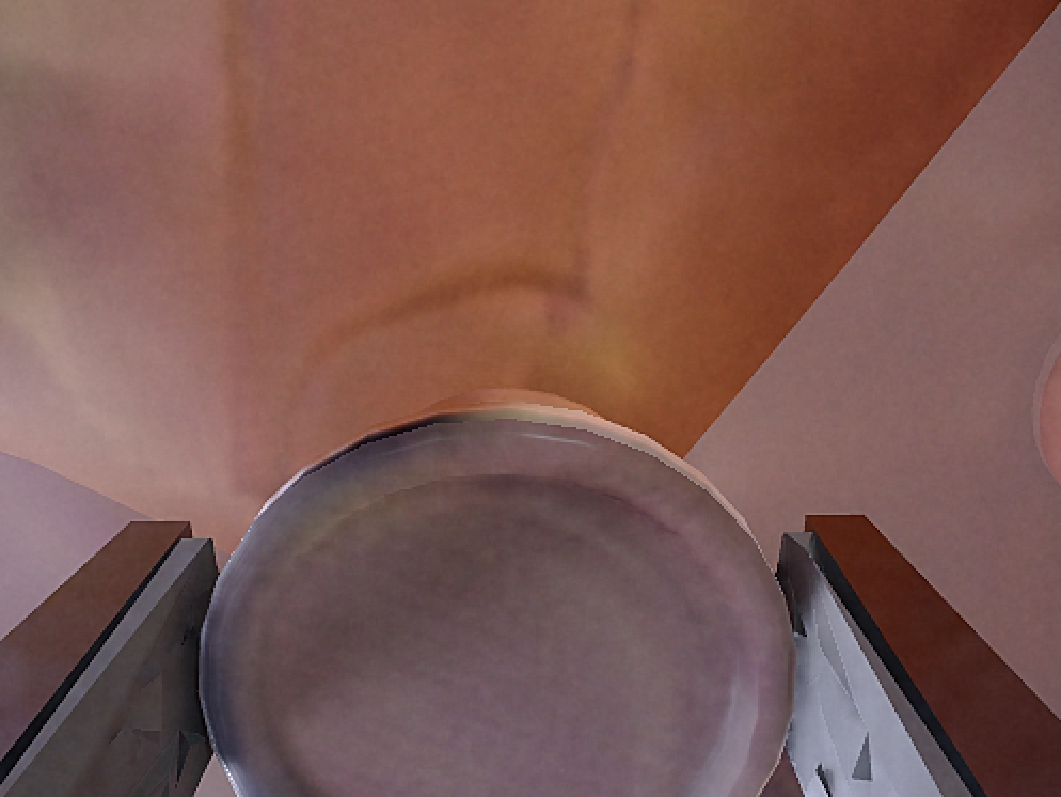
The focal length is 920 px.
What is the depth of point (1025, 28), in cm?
9.1
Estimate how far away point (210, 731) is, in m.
0.064
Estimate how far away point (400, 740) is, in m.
0.065
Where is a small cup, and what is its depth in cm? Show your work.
Pixel: (440, 682)
Edge pixels: (237, 794), (753, 536)
Size in pixels = √((753 − 237)² + (794 − 536)²) = 577 px
Physical size ≈ 4.0 cm
Distance from the camera = focal length × physical size ÷ size in pixels = 920 × 4.0 ÷ 577 = 6.4 cm
